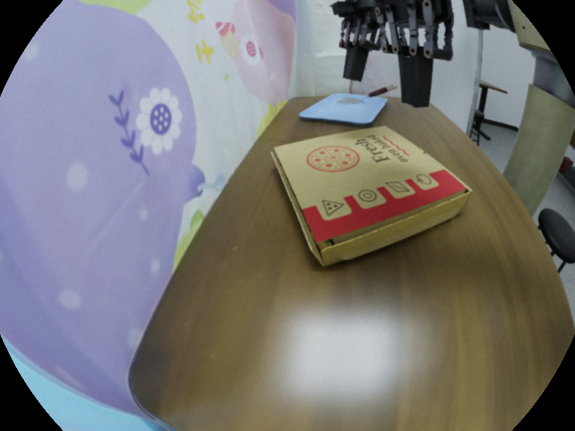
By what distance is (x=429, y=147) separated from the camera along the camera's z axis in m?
0.397

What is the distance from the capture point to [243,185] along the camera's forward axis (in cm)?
38.7

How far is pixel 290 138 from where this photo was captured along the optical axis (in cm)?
50.3

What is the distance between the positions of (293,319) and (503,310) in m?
0.254

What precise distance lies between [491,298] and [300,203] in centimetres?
27.0

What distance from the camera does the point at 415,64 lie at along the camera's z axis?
0.145 metres

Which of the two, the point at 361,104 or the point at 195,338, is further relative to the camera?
the point at 361,104

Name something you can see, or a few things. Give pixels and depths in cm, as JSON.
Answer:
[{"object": "silver spatula", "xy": [379, 92], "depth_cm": 58.7}, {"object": "brown cardboard pizza box", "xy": [397, 179], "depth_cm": 26.0}]

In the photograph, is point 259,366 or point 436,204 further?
point 436,204

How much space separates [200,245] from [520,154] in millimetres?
738

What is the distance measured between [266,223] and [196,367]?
211 mm

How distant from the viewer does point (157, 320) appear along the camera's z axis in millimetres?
212

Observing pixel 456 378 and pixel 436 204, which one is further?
pixel 436 204

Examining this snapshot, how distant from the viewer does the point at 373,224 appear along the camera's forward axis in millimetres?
215

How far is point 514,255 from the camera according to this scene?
7.04 inches

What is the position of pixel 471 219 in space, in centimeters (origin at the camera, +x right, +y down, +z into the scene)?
(28.0, 0.6, 24.2)

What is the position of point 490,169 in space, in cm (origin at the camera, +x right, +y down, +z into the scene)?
(44.7, -10.2, 31.5)

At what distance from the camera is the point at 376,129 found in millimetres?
383
